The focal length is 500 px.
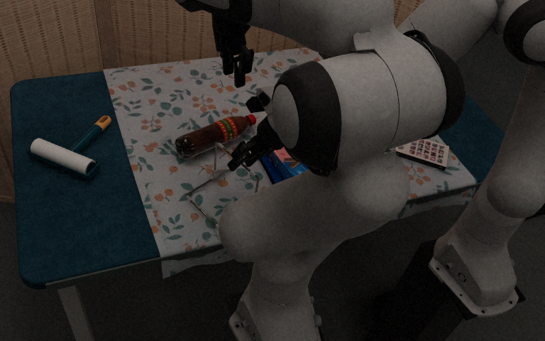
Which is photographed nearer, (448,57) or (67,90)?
(448,57)

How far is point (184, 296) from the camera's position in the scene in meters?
1.86

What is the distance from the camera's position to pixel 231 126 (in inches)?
53.97

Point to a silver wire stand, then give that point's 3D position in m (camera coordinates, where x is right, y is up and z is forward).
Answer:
(215, 172), at (-0.147, -0.005, 1.291)

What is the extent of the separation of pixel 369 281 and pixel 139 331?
895 millimetres

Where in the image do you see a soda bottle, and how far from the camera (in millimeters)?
(185,144), 1306 millimeters

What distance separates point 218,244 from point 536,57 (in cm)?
76.2

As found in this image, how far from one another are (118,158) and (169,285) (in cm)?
72.7

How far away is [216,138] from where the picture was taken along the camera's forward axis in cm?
134.7

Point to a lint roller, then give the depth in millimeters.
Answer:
(47,149), 1253 millimeters

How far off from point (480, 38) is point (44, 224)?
0.99 m

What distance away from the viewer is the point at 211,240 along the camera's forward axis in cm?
118.4

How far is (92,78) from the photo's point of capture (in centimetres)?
153.2

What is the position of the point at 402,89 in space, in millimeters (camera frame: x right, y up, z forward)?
(130, 81, 503)

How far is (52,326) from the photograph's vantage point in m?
1.73

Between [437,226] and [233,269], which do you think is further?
[437,226]

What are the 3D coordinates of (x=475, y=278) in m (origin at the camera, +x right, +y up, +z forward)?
(0.452, -0.239, 1.117)

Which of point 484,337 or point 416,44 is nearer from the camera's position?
point 416,44

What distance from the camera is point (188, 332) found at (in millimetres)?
1771

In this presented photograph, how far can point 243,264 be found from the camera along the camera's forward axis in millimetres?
1986
